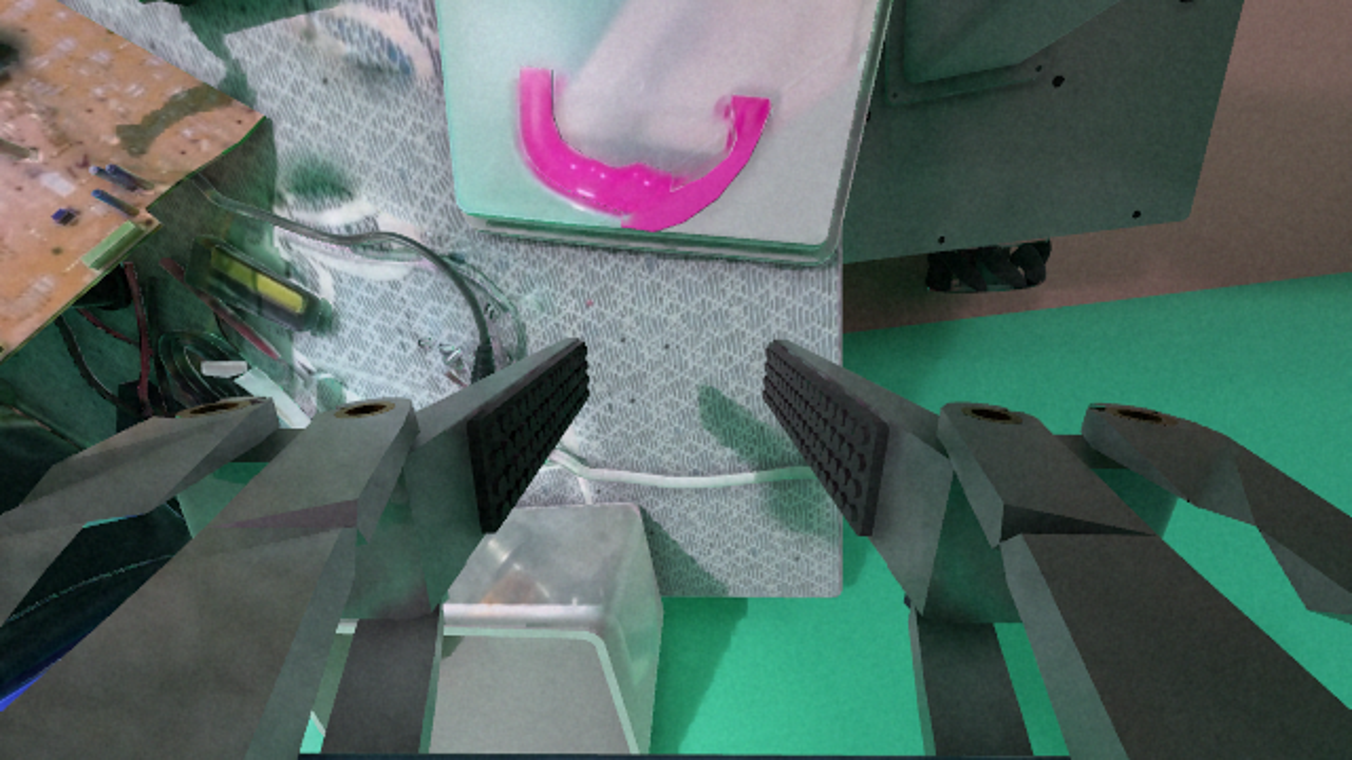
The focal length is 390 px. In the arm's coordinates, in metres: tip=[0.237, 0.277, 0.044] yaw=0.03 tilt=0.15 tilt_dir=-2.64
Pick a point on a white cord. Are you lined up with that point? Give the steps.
White cord: pixel (674, 482)
Spot straight below the gripper: (693, 329)
Gap right in the picture ≈ -0.008 m
Gap up in the picture ≈ -0.087 m
Picture right, in the arm's axes = (cos(yaw), sin(yaw)) = (cos(0.03), sin(0.03)) = (1.000, 0.030)
Picture up, in the arm's axes = (-sin(yaw), cos(yaw)) = (-0.030, 1.000)
Move = gap right × picture right + gap up × picture up = -0.008 × (1.000, 0.030) + (-0.087) × (-0.030, 1.000) = (-0.005, -0.087) m
Goal = tip + move = (0.237, 0.277) + (-0.005, -0.087) = (0.232, 0.190) m
Distance to move = √((-0.005)² + (-0.087)²) = 0.087 m
Lined up (within 0.02 m)? 0.087 ≥ 0.02, so no
